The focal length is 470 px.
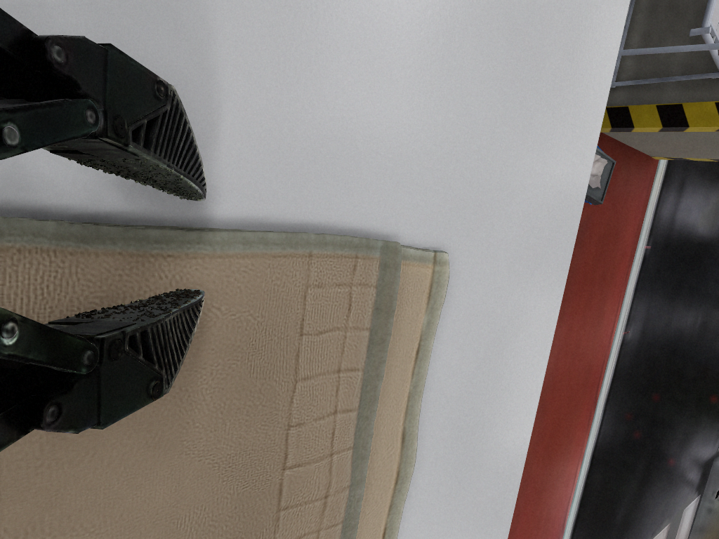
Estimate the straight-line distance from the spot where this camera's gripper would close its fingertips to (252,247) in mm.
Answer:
43

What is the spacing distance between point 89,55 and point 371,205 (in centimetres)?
19.7

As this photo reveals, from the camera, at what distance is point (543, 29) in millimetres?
360

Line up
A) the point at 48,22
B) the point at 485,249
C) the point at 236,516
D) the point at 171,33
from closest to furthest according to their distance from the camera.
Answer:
the point at 48,22
the point at 171,33
the point at 236,516
the point at 485,249

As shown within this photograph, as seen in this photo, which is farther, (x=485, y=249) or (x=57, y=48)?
(x=485, y=249)

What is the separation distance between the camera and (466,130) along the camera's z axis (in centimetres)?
33.3

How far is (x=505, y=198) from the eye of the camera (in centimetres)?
37.9

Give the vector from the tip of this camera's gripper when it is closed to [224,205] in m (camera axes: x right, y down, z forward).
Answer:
(0.002, -0.021, 0.036)

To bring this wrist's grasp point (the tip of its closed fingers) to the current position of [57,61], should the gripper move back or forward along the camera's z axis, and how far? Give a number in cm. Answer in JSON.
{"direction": "back", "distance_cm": 9.9}

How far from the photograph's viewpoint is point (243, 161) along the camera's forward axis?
238 mm

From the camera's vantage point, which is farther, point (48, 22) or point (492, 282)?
point (492, 282)

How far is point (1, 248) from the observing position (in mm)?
179

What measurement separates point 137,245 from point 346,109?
136 millimetres

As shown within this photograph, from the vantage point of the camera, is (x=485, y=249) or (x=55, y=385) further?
(x=485, y=249)

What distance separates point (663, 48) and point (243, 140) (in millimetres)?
1651

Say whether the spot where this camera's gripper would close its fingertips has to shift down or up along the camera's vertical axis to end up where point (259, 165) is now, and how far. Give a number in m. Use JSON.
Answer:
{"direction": "up", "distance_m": 0.043}

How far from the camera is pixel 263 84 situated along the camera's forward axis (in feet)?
0.771

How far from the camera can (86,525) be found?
8.77 inches

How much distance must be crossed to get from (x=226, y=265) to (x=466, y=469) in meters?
0.323

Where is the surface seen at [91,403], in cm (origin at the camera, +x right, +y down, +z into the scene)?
(-6.8, 3.4, 11.9)

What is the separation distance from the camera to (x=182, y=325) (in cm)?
17.3

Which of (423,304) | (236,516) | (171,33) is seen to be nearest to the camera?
(171,33)

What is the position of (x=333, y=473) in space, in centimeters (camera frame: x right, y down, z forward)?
(-1.7, 13.6, 31.3)

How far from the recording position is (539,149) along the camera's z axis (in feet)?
1.286

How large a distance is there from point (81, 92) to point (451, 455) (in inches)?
15.58

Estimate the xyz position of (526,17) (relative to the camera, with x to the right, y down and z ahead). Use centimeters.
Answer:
(12.3, -18.5, 34.5)

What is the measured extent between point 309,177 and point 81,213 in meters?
0.114
